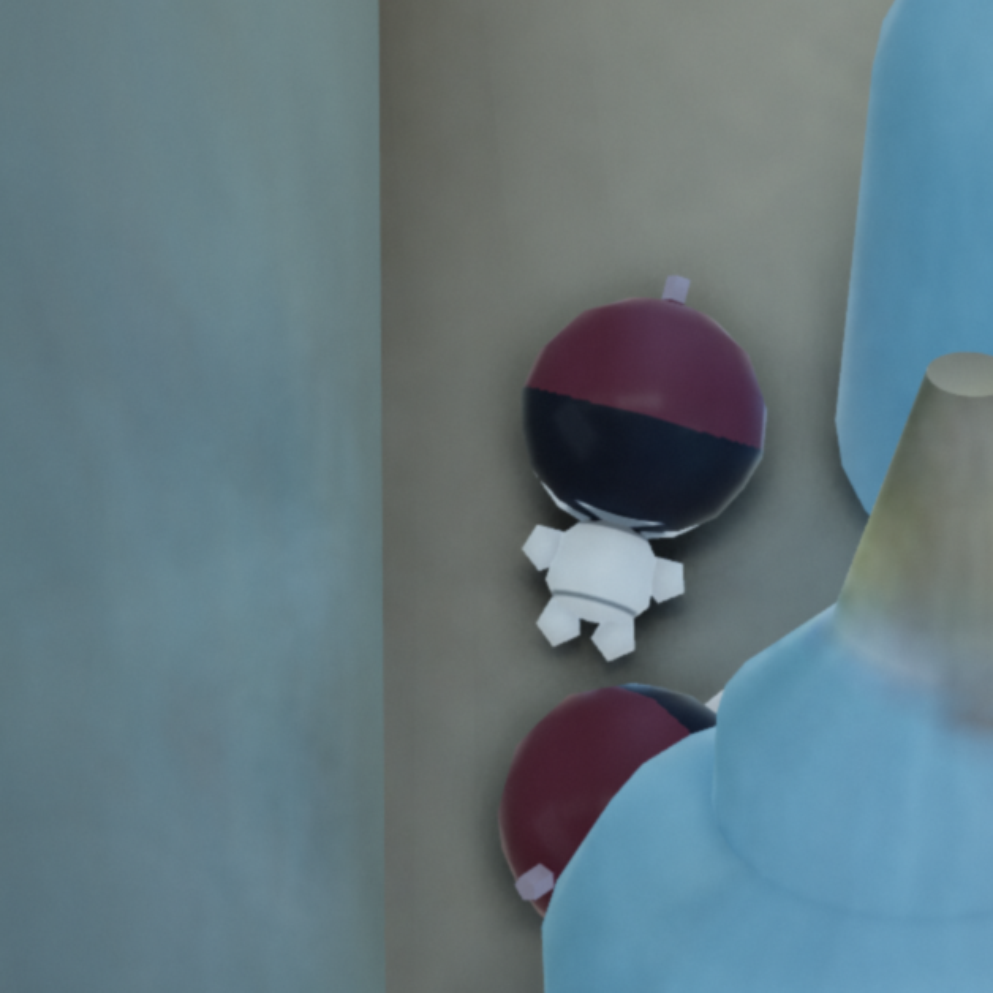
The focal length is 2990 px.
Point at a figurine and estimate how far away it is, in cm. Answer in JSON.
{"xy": [658, 394], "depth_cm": 24.5}
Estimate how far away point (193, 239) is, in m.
0.176
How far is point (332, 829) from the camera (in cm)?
21.6
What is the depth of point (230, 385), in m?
0.185
